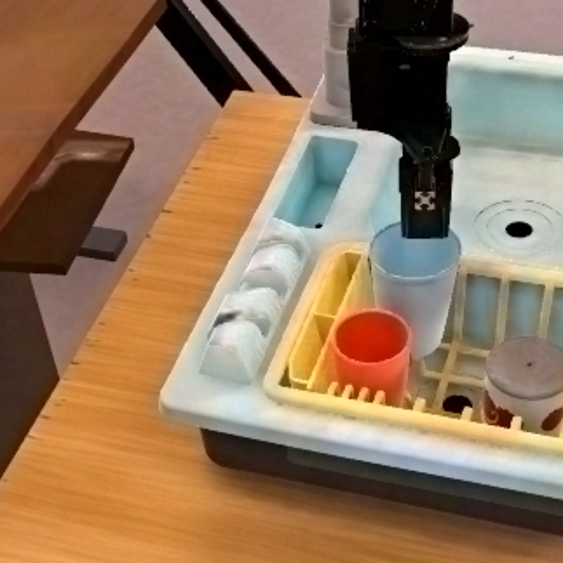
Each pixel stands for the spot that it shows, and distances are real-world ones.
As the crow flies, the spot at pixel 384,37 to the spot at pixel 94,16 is 0.419 meters.
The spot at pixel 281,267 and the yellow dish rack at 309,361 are 0.059 meters apart.
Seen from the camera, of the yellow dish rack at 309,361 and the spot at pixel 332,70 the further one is the spot at pixel 332,70.
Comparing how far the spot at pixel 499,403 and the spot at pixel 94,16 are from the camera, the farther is the spot at pixel 94,16.
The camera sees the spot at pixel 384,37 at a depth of 0.595 meters.
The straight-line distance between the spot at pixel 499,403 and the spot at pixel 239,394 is 0.138 meters.
